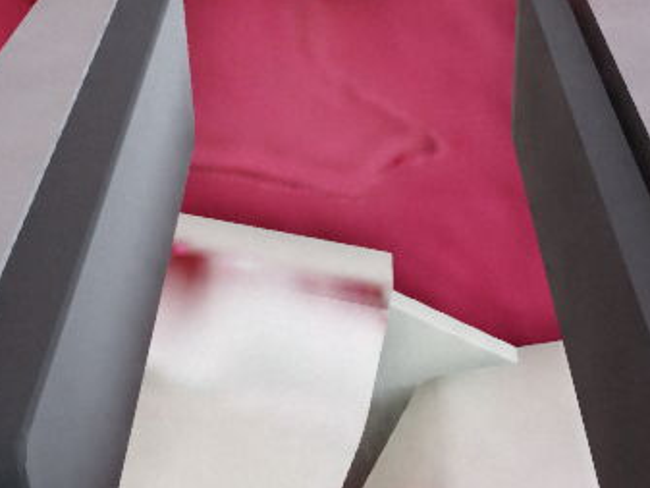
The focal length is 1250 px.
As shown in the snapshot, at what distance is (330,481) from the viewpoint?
10.9 cm

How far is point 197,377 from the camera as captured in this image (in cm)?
10.4

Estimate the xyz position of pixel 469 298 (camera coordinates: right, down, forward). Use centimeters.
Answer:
(1.3, 0.5, 11.6)

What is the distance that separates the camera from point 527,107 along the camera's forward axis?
0.245 ft

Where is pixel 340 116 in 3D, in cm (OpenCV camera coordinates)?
(0.1, -1.1, 10.6)

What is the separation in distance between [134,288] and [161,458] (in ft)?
0.165

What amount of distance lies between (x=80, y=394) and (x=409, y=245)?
0.067 metres

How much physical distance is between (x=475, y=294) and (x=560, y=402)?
0.041 feet

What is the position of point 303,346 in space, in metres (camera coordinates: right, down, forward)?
(-0.002, 0.009, 0.106)

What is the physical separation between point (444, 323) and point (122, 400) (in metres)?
0.062

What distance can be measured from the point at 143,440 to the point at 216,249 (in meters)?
0.017

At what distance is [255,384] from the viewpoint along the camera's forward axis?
0.105 m

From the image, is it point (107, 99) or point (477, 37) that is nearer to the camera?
point (107, 99)

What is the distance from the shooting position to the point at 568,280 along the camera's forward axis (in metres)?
0.062

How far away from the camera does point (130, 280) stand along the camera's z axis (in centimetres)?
5.9

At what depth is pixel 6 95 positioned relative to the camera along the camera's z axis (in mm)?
61

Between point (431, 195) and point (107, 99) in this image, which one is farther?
point (431, 195)

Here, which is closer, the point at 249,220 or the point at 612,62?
the point at 612,62

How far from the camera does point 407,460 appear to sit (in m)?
0.114

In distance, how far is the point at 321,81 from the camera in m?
0.105
